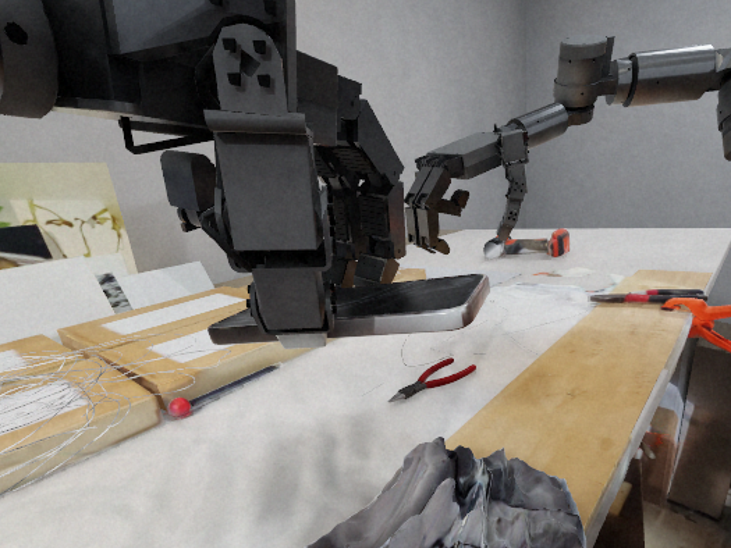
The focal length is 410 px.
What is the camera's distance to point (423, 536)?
23.6cm

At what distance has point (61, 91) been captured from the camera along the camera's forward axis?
0.533ft

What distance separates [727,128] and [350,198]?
25.90 inches

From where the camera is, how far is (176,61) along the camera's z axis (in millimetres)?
158

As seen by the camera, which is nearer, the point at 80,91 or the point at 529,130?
the point at 80,91

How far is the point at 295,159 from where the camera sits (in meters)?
0.152

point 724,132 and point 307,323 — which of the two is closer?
point 307,323

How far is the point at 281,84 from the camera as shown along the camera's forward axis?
0.141 meters

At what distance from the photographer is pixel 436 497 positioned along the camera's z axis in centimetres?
24.6

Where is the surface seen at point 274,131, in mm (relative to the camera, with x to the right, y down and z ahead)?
(-23, -40, 146)

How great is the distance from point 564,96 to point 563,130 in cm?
4.6

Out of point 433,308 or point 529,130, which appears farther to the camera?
point 529,130

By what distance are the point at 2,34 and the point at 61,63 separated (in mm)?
13

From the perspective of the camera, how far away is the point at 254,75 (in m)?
0.141

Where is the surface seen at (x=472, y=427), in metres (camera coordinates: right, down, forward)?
(0.119, 0.163, 0.387)

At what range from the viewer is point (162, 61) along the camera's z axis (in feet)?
0.507

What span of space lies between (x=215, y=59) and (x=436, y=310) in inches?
4.75
